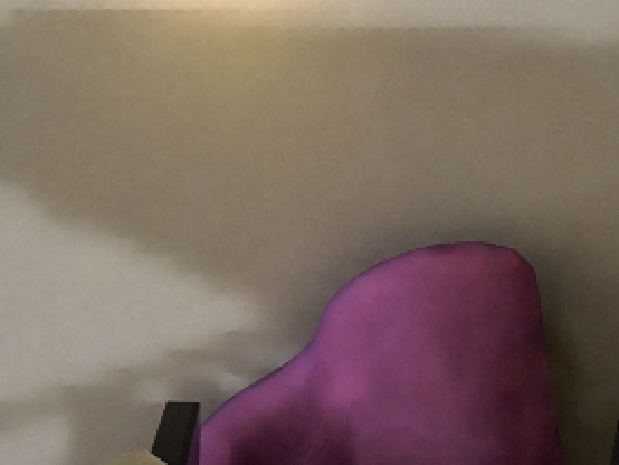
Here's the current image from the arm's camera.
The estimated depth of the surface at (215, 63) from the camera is 156 millimetres.
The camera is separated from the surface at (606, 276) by 170 millimetres.
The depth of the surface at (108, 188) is 160 millimetres.
